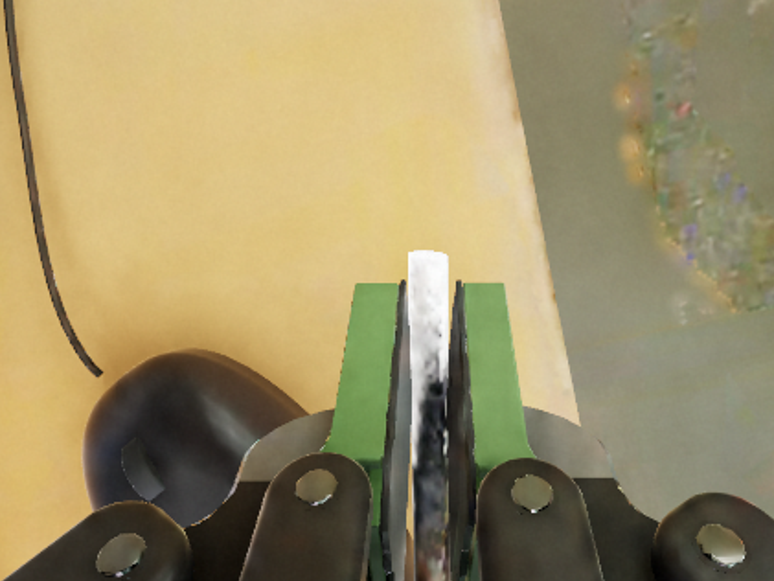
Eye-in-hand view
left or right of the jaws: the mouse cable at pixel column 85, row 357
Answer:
Left.
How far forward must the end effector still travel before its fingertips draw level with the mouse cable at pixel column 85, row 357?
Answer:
Approx. 0.039 m.
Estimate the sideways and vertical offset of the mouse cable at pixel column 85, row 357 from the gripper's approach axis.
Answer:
0.092 m left, 0.038 m down.
